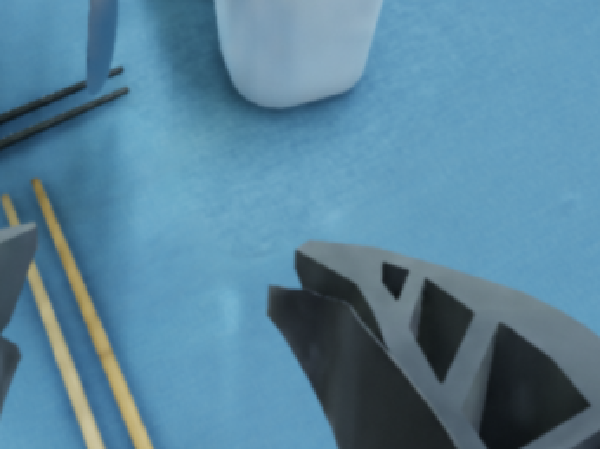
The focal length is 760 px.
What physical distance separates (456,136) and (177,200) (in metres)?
0.140

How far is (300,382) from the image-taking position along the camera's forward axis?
33.9 cm

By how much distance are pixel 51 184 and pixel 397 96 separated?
0.597 feet

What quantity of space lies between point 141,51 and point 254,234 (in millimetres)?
125

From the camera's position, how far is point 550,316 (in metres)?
0.092

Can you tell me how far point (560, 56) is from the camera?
0.415 metres

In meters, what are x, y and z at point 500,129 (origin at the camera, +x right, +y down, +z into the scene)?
(0.096, -0.048, 0.395)

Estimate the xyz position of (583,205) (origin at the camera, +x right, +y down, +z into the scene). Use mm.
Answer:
(127, -10, 381)

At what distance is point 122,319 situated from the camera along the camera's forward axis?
34.4 cm

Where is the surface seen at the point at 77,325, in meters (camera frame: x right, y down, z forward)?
(-0.102, 0.046, 0.342)

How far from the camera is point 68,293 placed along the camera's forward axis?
0.347 metres

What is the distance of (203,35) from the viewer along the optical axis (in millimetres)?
411

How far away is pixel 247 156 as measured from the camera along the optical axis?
382 mm

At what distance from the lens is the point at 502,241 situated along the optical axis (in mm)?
371

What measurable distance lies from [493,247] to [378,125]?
7.9 cm

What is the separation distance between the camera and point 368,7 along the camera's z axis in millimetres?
334

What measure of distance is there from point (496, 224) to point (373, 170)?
60mm
